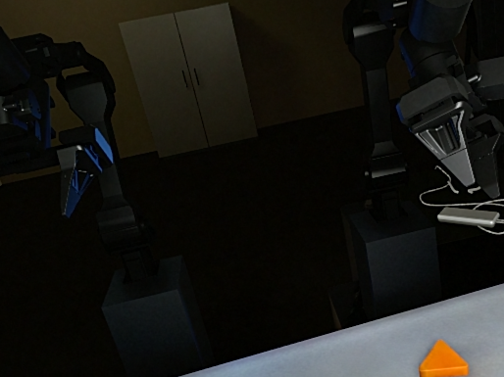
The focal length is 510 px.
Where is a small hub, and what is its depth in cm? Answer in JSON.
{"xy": [448, 217], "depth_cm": 111.2}
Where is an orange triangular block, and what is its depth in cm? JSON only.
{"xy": [452, 362], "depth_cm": 62.6}
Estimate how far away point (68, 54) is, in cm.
79.2
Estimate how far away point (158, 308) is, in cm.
95.1
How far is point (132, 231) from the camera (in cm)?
91.5
